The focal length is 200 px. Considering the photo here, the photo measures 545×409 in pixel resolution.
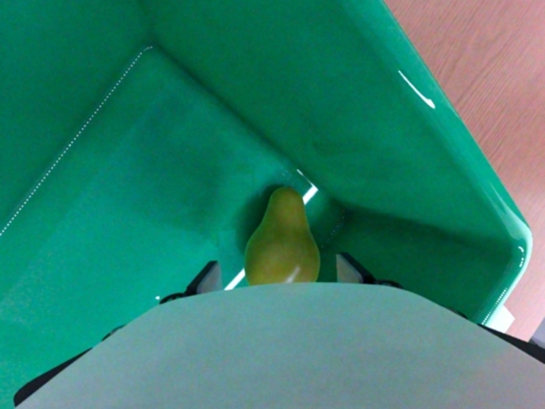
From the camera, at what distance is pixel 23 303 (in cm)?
15.6

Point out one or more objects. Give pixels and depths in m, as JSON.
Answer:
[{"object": "yellow green pear", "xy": [292, 243], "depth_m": 0.147}]

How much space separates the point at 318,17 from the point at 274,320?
0.10m

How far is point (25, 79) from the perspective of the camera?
0.10 metres

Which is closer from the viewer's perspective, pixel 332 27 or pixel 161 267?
pixel 332 27

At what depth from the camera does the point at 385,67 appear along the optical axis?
7.3cm

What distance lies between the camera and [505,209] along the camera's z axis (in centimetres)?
10.0

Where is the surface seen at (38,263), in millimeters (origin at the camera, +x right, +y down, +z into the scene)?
(-181, 46, 154)

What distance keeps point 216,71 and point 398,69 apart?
4.44 inches

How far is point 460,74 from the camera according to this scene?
0.24m

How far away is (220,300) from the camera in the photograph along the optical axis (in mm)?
66

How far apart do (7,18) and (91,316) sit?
0.652ft

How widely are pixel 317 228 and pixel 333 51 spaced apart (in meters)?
0.16

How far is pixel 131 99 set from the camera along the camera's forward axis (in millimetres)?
152

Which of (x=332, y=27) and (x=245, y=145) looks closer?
(x=332, y=27)

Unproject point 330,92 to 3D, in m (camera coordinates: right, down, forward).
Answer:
(0.028, -0.054, 0.096)

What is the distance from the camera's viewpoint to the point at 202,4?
94mm

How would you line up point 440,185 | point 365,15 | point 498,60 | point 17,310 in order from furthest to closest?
point 498,60, point 17,310, point 440,185, point 365,15
